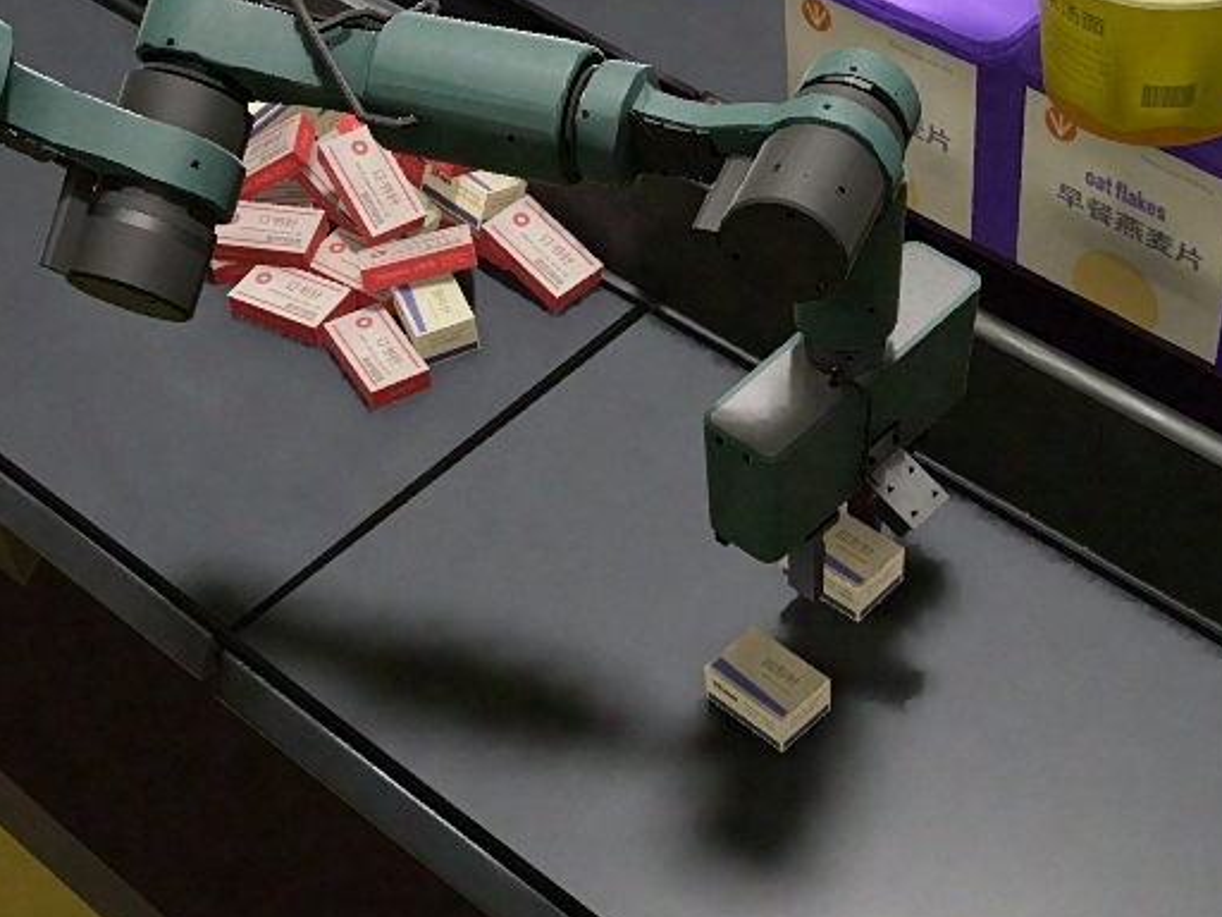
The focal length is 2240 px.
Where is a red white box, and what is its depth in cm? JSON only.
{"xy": [383, 268], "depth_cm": 132.3}
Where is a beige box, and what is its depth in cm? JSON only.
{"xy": [855, 576], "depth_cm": 112.4}
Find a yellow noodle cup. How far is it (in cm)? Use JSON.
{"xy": [1165, 48], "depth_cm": 104.3}
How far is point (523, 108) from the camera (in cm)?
91.5
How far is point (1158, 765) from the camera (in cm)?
109.6
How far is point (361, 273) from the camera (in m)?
1.323
